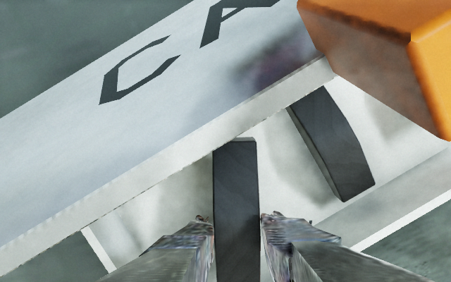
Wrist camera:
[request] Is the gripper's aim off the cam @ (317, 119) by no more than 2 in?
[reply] Yes
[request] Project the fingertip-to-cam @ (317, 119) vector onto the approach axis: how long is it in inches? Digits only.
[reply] 1.1
